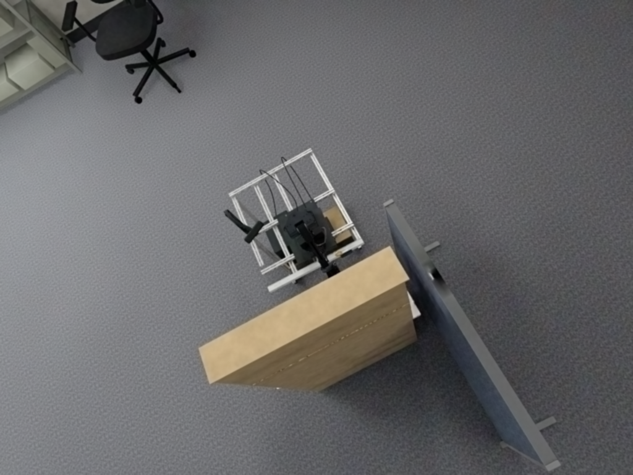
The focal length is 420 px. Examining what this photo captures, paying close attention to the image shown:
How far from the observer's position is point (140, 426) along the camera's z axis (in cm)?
246.7

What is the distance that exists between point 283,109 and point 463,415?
2288 millimetres

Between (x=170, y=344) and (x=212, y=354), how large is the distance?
5.077 ft

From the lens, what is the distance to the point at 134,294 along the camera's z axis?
2.804 m

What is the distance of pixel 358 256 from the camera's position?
249.9 cm

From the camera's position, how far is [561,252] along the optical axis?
221.8cm

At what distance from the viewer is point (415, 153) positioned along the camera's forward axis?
2.647 m

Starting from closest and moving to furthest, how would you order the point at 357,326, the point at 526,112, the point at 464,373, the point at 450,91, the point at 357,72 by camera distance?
the point at 357,326
the point at 464,373
the point at 526,112
the point at 450,91
the point at 357,72

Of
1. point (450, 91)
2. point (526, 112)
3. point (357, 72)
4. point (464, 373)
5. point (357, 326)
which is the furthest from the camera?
point (357, 72)

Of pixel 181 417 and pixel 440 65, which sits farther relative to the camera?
pixel 440 65

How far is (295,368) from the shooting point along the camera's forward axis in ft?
4.908

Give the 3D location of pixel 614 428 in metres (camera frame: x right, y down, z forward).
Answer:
(1.355, 0.868, 1.895)

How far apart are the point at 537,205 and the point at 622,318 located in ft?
2.293

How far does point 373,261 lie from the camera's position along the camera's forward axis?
3.920 feet

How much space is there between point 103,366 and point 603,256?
9.799 ft

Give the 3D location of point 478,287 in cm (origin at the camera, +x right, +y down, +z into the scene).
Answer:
(87.8, 27.0, 226.2)

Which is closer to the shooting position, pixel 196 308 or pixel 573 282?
pixel 573 282

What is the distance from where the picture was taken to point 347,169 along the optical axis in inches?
107.45

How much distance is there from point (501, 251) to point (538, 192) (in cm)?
41.4

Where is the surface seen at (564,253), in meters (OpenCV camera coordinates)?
(1.318, 0.087, 2.211)

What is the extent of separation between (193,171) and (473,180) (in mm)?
1929

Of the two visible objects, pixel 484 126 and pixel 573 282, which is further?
pixel 484 126

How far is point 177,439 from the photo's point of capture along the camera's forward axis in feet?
7.820
